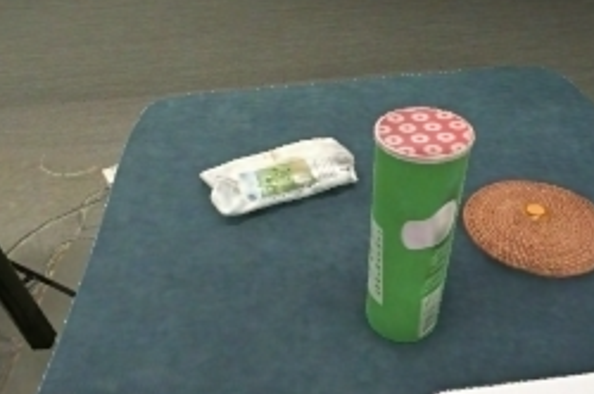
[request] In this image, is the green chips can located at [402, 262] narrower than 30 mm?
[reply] No
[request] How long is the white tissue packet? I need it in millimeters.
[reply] 186 mm
